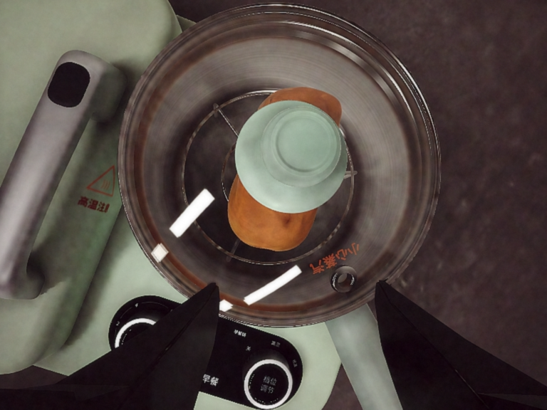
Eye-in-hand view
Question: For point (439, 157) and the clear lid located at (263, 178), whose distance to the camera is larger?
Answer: point (439, 157)

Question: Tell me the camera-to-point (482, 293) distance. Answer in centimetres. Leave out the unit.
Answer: 34.3

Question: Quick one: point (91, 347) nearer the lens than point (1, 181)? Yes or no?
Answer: No

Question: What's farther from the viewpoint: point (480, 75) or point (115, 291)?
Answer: point (480, 75)

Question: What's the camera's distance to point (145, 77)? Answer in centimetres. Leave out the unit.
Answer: 17.1

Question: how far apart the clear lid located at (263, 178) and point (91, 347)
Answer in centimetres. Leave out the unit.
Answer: 18.2

